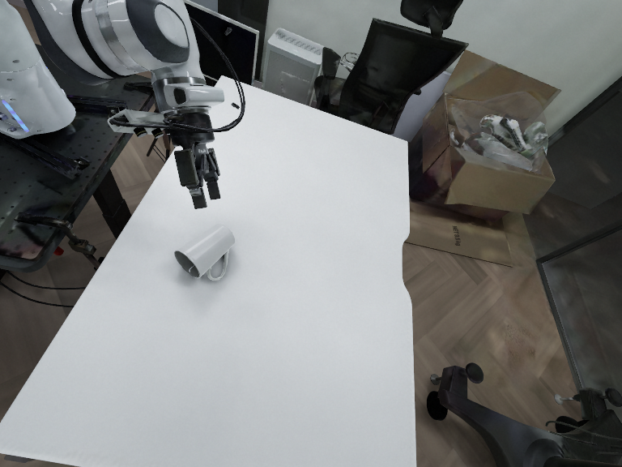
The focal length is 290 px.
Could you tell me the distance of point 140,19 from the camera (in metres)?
0.371

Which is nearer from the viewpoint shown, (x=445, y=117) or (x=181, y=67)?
(x=181, y=67)

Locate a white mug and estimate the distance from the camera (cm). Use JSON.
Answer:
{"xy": [206, 245], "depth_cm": 68.8}

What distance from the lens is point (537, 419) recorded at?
153.3 centimetres

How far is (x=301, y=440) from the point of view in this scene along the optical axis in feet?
2.001

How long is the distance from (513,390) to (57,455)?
1934mm

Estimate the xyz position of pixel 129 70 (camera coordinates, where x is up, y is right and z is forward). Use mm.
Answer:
(236, -263, 425)

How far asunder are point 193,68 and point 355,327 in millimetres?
669

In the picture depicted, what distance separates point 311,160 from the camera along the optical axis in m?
1.037

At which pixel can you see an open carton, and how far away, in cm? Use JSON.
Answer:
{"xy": [483, 157], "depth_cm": 176.6}

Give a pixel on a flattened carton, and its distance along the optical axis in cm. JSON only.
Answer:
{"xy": [451, 233], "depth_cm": 206.1}

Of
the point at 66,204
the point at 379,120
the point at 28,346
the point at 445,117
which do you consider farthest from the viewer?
the point at 445,117

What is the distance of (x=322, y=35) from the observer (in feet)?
6.511

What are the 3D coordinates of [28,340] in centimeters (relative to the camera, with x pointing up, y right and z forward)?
(-42.4, -111.4, 115.4)

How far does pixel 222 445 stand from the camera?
0.571 metres

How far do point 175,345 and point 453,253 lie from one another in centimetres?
183.9

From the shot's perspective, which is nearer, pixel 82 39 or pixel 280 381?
pixel 82 39

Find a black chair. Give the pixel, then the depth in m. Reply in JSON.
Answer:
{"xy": [393, 83], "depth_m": 1.427}

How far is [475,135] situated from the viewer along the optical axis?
1.799 meters

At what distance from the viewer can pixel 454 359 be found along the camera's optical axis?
5.205 ft

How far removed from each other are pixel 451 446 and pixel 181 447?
1340 mm
